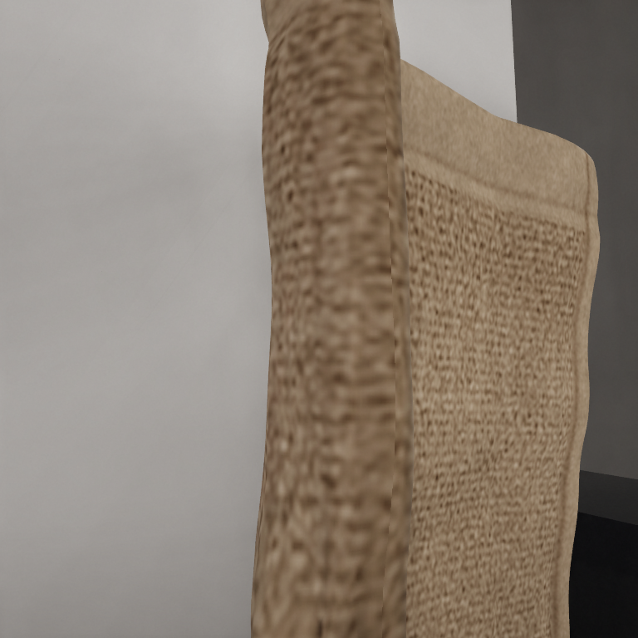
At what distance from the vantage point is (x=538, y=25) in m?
1.519

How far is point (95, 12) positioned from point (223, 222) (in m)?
0.056

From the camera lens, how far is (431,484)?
171 mm

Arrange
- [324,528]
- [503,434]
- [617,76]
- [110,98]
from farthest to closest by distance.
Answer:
[617,76], [503,434], [110,98], [324,528]

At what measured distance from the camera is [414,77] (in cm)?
16.6

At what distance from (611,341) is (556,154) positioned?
5.065 feet

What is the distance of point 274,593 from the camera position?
0.277ft

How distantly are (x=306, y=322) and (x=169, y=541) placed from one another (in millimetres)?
88

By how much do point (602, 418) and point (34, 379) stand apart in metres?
1.615

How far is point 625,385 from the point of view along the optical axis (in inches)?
64.25

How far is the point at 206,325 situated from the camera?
6.60 inches

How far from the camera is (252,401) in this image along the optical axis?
0.173 meters

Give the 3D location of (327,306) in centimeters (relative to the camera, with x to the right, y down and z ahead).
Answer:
(0.1, -0.2, 9.6)

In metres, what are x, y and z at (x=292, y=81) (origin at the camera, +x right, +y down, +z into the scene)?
(-0.004, -0.036, 0.103)

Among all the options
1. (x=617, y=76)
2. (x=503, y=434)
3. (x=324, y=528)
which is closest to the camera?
(x=324, y=528)

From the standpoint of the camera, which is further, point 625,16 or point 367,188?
point 625,16

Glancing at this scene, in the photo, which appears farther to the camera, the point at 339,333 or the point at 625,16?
the point at 625,16

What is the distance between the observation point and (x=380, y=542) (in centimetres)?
8.7

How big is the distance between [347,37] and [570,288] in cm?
13.5

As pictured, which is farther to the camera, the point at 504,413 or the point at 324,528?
the point at 504,413

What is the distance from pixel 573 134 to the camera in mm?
1570

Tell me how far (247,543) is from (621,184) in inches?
67.83

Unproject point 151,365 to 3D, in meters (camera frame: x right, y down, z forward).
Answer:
(-0.039, 0.011, 0.160)
